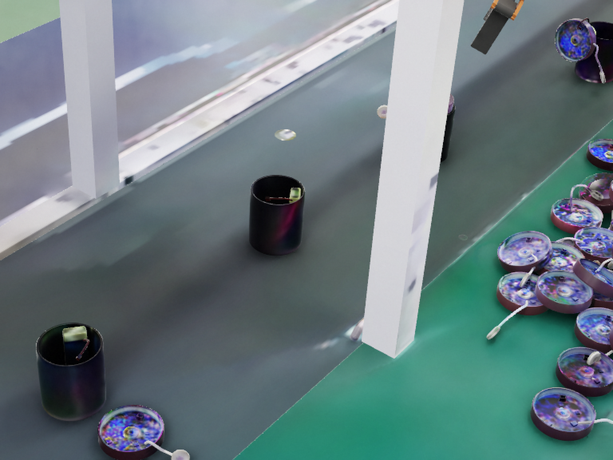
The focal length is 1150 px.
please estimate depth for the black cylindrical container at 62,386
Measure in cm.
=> About 106.2 centimeters
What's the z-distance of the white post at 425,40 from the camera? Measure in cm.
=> About 96.3 centimeters
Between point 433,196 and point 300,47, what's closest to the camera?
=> Point 433,196
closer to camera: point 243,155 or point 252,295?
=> Point 252,295
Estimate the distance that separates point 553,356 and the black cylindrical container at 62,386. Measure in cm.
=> About 49.7 centimeters
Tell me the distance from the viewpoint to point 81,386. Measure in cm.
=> About 106.6 centimeters
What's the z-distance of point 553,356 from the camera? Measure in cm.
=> About 119.2 centimeters
